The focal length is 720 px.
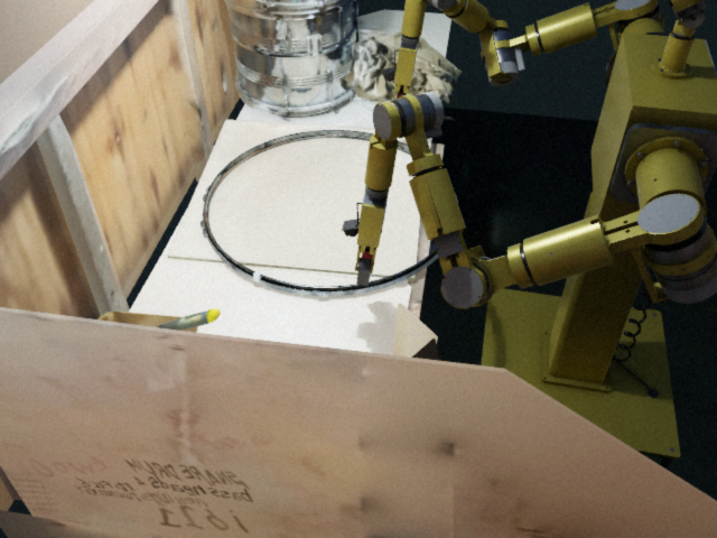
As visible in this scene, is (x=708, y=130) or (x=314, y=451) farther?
(x=708, y=130)

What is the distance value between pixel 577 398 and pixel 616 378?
137 mm

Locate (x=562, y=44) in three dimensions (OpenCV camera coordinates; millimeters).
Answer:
(492, -541, 1726)

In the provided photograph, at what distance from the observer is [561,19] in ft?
5.585

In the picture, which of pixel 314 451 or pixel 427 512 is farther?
pixel 427 512

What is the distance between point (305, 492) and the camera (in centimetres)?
94.9

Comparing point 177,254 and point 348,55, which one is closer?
point 177,254

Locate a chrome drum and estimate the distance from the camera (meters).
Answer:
(288, 93), 1.950 meters

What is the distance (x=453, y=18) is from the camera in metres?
1.659

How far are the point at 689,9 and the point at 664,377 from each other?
1.036 m

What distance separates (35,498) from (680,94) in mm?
1281

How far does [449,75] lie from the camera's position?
217.7 centimetres

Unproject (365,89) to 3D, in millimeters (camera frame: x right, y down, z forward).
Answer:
(20, -505, 2013)

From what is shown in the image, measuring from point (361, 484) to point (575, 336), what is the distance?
1.035 meters

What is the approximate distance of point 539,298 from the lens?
7.003 ft

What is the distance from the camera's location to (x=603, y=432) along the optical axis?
75.8cm

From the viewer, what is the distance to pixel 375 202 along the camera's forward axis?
49.39 inches

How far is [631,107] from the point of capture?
127.4 cm
